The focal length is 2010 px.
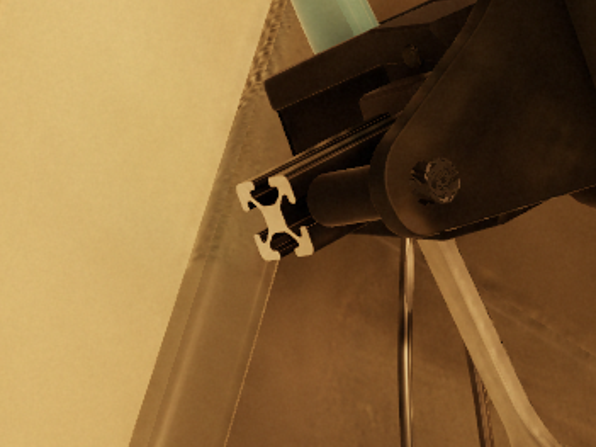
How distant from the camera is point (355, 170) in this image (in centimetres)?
23.6

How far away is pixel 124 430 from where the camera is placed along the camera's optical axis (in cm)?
31.2

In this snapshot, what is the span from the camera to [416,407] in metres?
0.433

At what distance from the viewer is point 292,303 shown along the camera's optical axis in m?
0.427

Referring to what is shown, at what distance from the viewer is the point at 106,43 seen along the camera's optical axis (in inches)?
13.65

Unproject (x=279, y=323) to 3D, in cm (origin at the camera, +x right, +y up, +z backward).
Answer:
(-0.4, -2.1, -42.2)

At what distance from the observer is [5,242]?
0.316 m

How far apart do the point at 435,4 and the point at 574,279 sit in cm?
18.9

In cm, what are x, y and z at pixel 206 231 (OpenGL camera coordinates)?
(-1.5, -0.1, -33.6)

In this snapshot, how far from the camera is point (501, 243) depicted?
44.8 cm

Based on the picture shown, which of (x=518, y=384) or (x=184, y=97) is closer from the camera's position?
(x=518, y=384)

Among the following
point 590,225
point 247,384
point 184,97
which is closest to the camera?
point 184,97

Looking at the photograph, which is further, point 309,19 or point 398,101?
point 309,19

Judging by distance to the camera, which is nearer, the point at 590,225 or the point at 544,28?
the point at 544,28

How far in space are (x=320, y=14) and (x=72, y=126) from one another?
2.31 inches

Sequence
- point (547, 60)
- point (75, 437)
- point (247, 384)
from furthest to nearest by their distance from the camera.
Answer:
point (247, 384) > point (75, 437) > point (547, 60)

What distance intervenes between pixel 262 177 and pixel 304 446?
173 mm

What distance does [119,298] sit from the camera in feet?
1.060

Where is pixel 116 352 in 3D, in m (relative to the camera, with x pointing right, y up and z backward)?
(-0.029, -0.020, -0.318)

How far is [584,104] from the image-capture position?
24.7 cm

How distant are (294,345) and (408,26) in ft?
0.555

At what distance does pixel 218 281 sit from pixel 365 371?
0.106 metres

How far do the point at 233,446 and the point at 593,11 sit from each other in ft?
0.587
